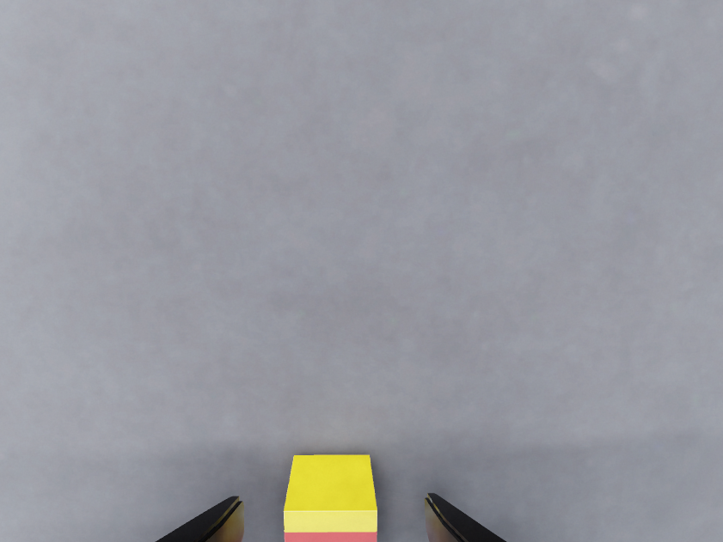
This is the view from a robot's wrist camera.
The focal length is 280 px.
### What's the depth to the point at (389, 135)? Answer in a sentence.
Along the camera's viewing axis, the point at (389, 135) is 3.3 inches out.

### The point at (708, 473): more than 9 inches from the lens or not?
No

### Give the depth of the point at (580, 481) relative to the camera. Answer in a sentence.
Along the camera's viewing axis, the point at (580, 481) is 4.3 inches out.

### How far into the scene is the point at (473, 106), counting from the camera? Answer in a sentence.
The distance between the camera and the point at (473, 106) comes out to 3.3 inches.

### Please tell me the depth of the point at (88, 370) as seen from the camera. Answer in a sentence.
From the lens, the point at (88, 370) is about 3.4 inches away.

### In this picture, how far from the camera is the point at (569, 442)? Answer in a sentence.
The point at (569, 442) appears at a camera distance of 4.2 inches.

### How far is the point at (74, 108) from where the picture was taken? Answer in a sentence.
The range from the camera to the point at (74, 108) is 2.9 inches.

